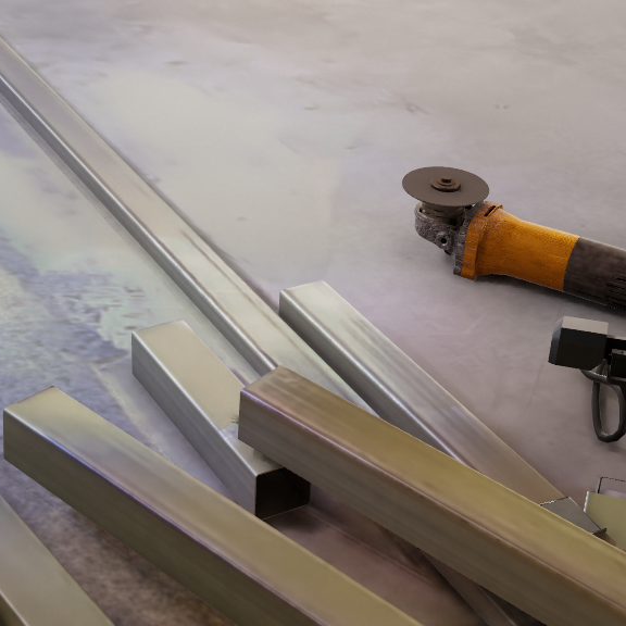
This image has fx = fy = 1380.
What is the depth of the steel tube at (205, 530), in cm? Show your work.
True size ~ 6.7 cm
Endpoints: (173, 580), (227, 497)
Size in the image = sqrt((227 - 173)**2 + (580 - 497)**2) = 99 px
Depth = focal length * true size / size in the image = 1380 * 6.7 / 99 = 93.4 cm
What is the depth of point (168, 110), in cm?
174.1
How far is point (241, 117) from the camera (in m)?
1.72
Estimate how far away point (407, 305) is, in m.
1.34
